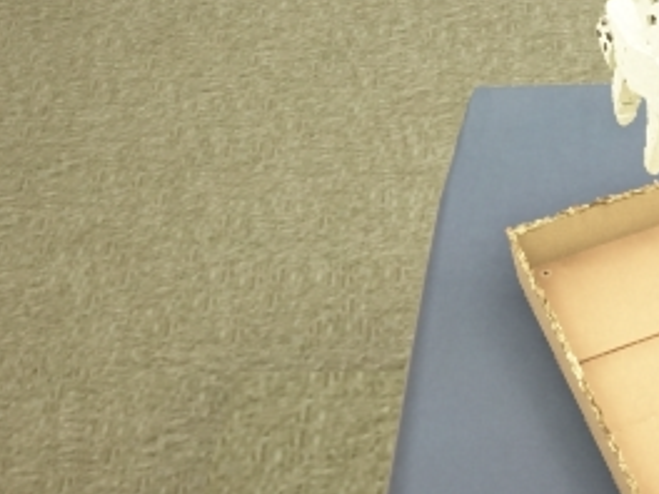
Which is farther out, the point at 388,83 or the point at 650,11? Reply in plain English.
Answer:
the point at 388,83
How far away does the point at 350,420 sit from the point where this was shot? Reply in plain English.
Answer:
The point at 350,420 sits about 190 centimeters away.
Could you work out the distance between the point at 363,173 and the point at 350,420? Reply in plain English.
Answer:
40 centimeters
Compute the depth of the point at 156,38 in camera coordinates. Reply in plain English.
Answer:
About 245 centimeters from the camera.
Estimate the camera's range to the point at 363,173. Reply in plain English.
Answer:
Close to 217 centimeters.
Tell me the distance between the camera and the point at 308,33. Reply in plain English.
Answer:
240 centimeters, roughly.
